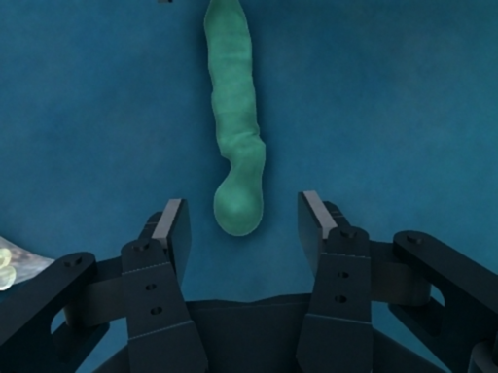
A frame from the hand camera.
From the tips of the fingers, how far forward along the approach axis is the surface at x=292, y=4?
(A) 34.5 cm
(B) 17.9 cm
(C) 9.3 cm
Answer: (C) 9.3 cm
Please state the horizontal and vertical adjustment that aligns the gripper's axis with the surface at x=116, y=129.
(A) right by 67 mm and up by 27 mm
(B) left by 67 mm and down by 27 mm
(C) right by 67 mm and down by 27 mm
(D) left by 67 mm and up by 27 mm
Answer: (D) left by 67 mm and up by 27 mm
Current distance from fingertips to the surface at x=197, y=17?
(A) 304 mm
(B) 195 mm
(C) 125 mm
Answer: (C) 125 mm
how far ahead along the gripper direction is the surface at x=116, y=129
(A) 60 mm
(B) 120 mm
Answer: (A) 60 mm
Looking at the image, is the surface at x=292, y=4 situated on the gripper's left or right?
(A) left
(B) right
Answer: (B) right
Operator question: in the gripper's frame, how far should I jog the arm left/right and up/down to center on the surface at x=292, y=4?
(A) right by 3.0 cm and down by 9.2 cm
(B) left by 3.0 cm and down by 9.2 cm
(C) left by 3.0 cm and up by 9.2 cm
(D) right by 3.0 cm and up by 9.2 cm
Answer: (D) right by 3.0 cm and up by 9.2 cm
